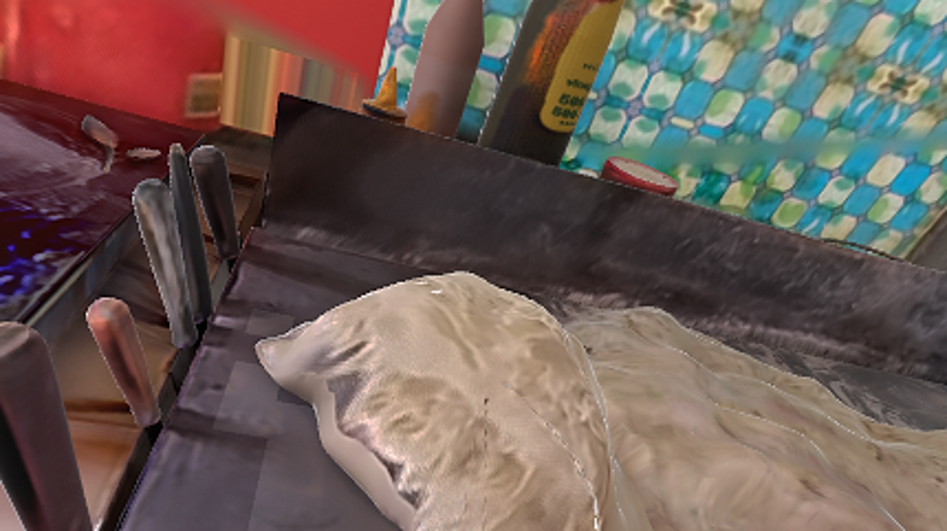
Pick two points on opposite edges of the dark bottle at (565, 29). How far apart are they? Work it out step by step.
True size: about 7.4 cm
Edges: (524, 14), (608, 46)
Size in the image = sqrt((608 - 524)^2 + (46 - 14)^2) = 90 px
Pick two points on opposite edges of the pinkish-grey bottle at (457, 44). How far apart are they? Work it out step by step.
True size: about 5.8 cm
Edges: (423, 36), (481, 51)
Size in the image = sqrt((481 - 423)^2 + (51 - 36)^2) = 60 px
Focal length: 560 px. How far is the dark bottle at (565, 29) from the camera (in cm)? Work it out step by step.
Depth = focal length * true size / size in the image = 560 * 7.4 / 90 = 46.0 cm
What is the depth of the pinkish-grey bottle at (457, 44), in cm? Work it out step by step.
Depth = focal length * true size / size in the image = 560 * 5.8 / 60 = 54.1 cm
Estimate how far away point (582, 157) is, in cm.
66.5
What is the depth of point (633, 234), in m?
0.545
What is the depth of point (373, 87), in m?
0.609
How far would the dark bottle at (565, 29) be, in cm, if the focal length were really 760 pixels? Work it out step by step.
Depth = focal length * true size / size in the image = 760 * 7.4 / 90 = 62.5 cm
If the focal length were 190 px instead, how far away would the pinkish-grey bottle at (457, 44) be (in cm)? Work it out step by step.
Depth = focal length * true size / size in the image = 190 * 5.8 / 60 = 18.4 cm
